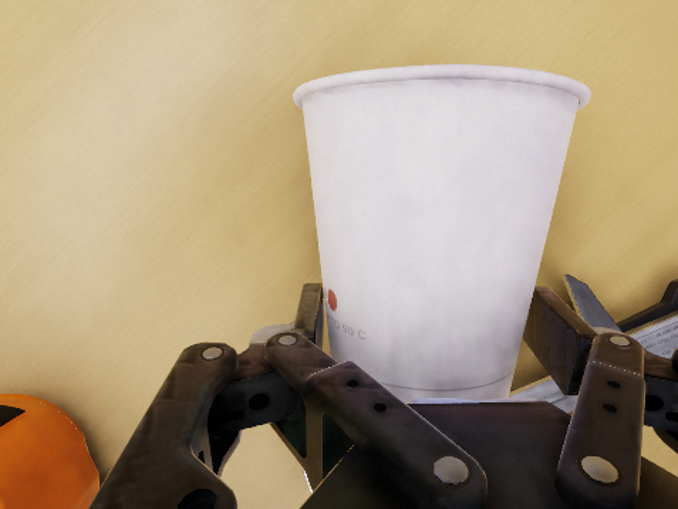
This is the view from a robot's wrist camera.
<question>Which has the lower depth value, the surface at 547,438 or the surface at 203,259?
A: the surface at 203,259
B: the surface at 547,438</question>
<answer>B</answer>
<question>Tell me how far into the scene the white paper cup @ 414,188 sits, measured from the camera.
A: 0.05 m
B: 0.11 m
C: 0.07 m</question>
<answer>B</answer>
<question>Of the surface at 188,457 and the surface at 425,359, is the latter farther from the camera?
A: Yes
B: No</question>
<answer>A</answer>
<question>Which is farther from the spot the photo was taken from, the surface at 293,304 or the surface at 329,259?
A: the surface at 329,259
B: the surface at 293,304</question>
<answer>B</answer>
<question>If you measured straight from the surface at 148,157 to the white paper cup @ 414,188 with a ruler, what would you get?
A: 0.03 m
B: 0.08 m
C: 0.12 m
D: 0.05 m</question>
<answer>C</answer>
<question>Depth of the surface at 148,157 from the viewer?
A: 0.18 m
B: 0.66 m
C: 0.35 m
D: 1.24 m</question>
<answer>A</answer>
